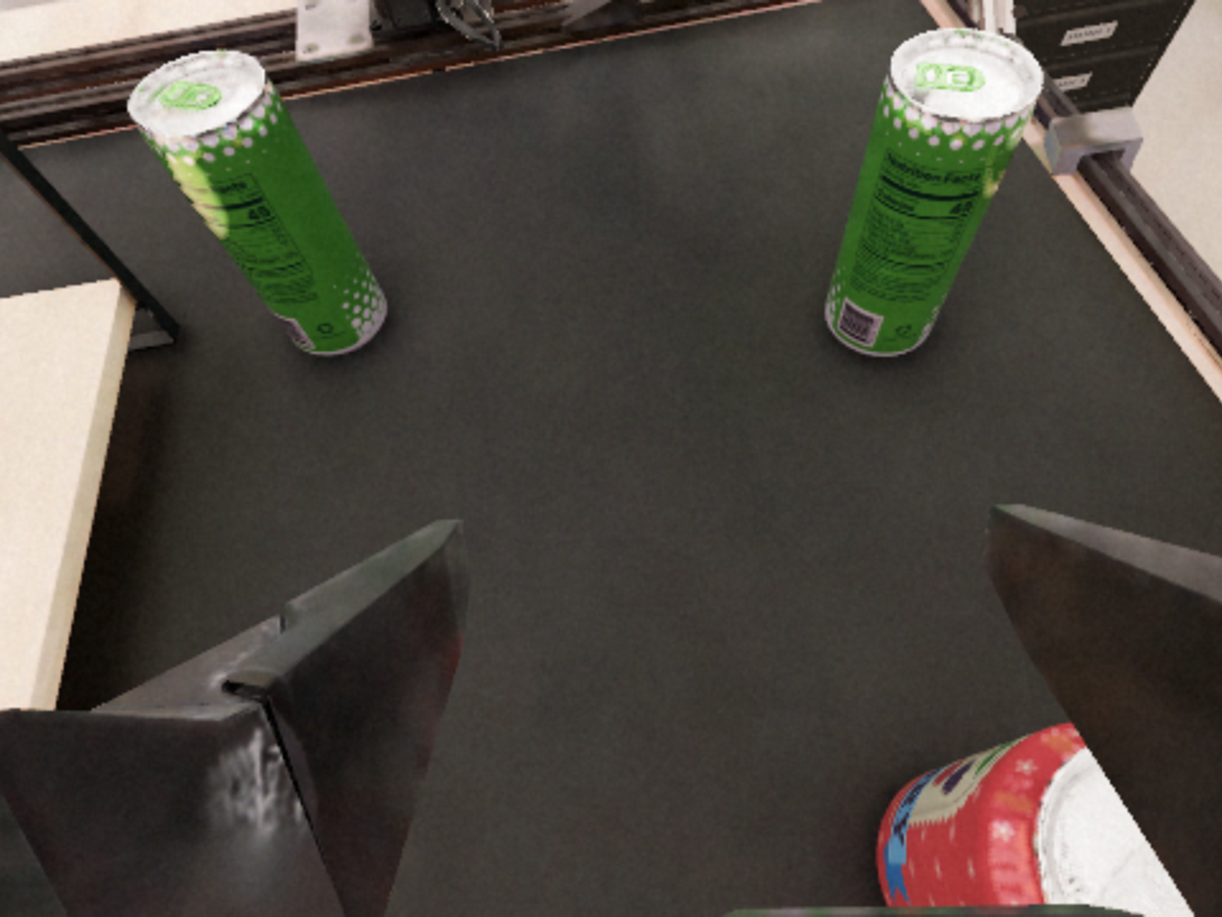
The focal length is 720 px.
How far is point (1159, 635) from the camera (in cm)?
7.7
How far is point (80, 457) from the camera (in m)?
0.306
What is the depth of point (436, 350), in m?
0.380
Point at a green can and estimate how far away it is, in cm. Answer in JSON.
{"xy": [983, 103], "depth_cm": 25.1}
